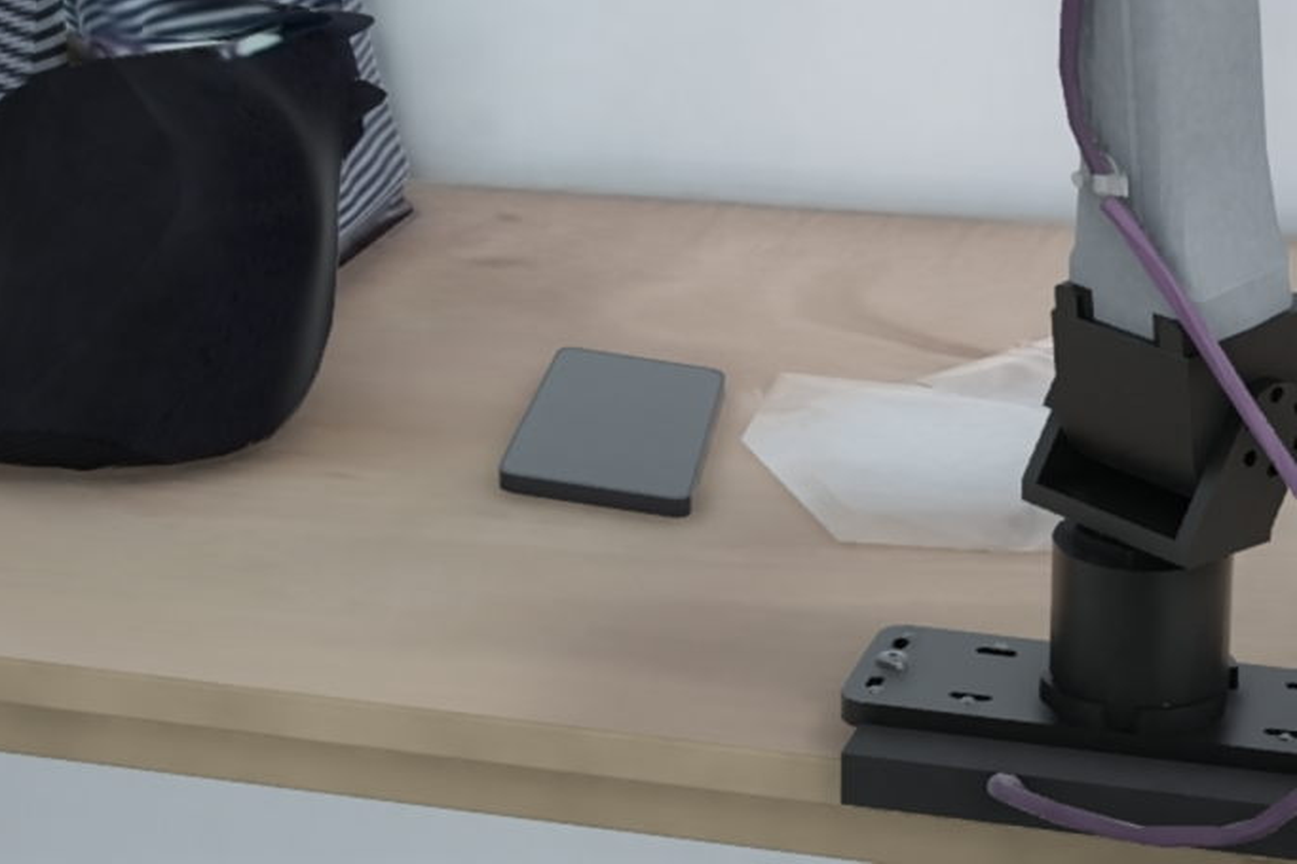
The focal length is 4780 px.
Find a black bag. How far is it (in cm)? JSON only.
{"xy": [164, 253], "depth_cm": 188.7}
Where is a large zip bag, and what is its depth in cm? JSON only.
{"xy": [902, 481], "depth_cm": 189.4}
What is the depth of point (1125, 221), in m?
1.58
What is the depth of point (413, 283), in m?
2.15
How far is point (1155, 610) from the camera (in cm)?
161.5
